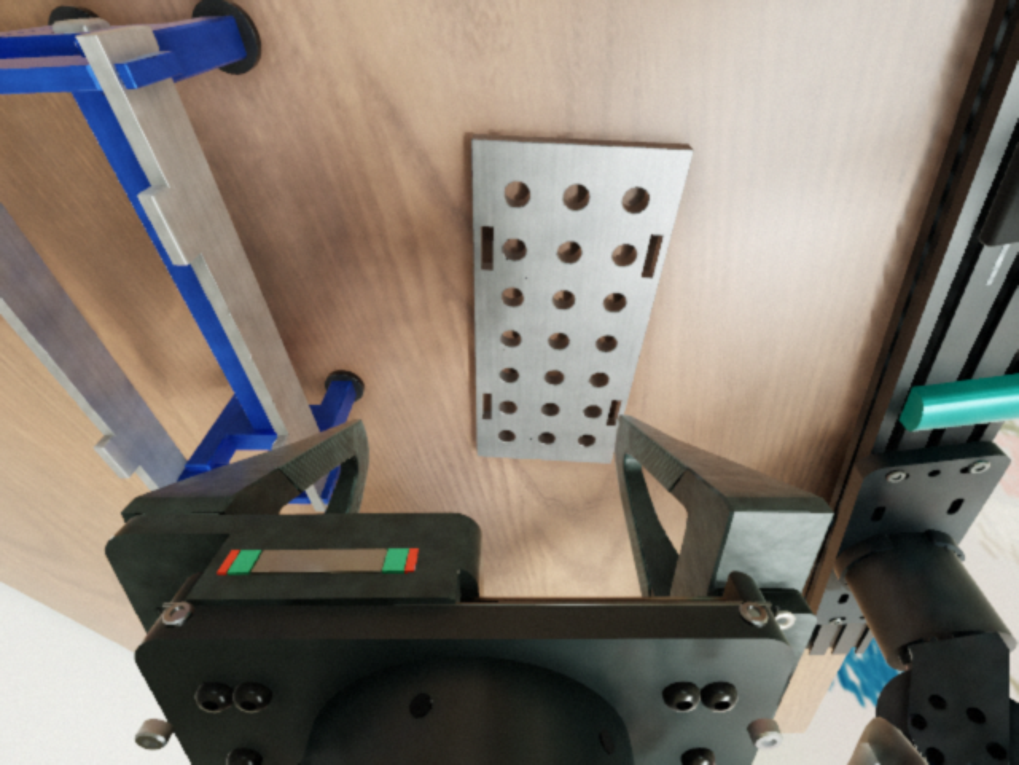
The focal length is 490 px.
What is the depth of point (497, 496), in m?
0.35
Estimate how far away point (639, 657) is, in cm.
7.5
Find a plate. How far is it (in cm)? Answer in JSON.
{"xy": [634, 225], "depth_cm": 20.3}
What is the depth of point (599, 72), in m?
0.17
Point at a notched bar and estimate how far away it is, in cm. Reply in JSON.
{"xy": [121, 426], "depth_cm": 19.8}
